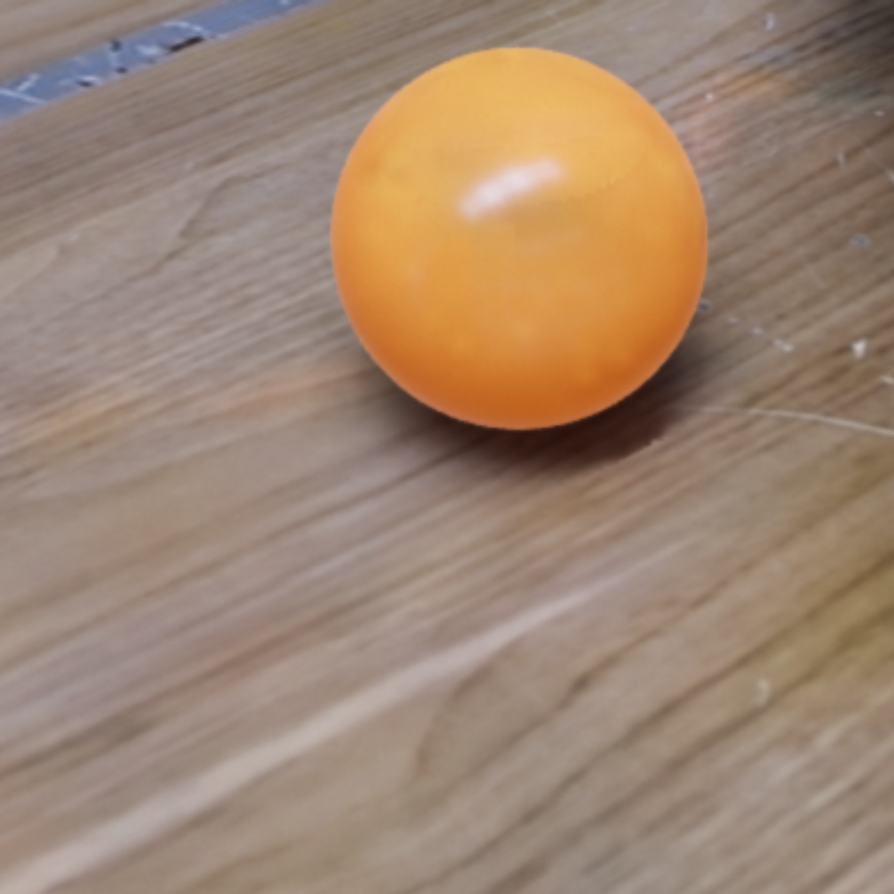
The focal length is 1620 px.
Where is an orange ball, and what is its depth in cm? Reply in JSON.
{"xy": [465, 269], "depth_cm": 29.7}
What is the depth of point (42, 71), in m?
0.465
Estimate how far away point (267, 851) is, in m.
0.279
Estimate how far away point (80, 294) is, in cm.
39.1
